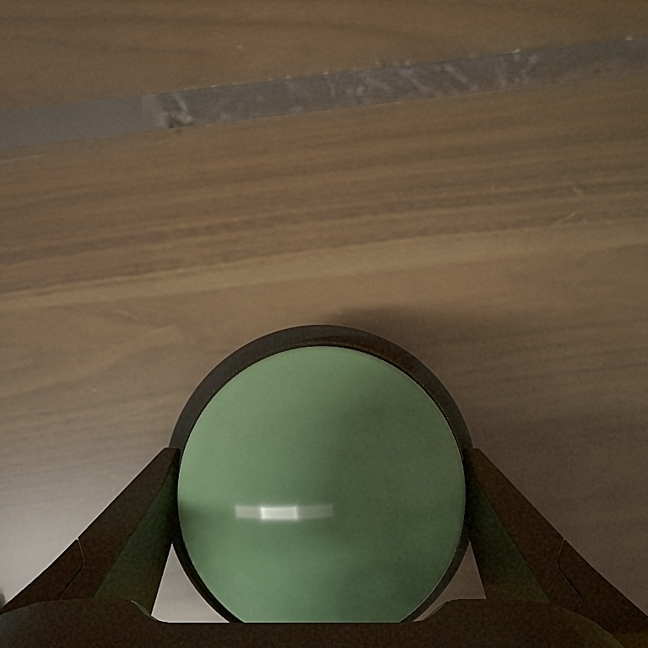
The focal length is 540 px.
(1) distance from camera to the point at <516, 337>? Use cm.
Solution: Estimated at 22.3cm.
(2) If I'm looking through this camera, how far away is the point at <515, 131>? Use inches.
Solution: Looks like 9.5in.
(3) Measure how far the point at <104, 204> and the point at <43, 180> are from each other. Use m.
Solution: About 0.029m.
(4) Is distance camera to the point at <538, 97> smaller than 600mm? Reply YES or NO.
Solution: YES
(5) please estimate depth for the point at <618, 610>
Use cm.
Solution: It's about 9.6cm away.
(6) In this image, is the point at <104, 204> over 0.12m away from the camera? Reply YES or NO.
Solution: YES
